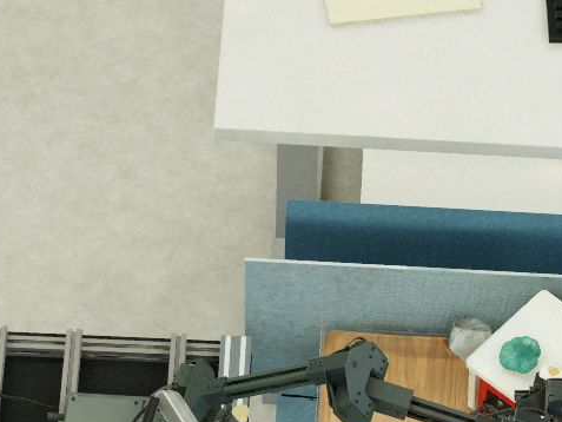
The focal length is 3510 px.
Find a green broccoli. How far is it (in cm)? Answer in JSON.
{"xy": [522, 360], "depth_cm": 437.5}
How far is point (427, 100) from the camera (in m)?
4.716
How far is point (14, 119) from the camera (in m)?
5.585
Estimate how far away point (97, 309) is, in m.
5.386
